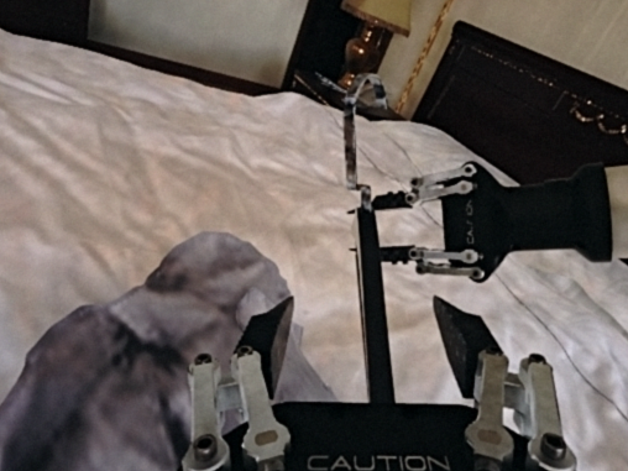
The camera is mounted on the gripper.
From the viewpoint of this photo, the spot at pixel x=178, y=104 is 1329 millimetres away.
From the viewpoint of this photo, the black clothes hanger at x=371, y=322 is 242 millimetres away.
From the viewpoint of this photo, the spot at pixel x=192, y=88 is 1458 millimetres away.
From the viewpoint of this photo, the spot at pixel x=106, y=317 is 513 millimetres away.
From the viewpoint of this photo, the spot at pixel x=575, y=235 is 251 millimetres away.
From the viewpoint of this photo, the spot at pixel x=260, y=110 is 1613 millimetres away.
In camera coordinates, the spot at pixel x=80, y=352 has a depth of 470 millimetres.
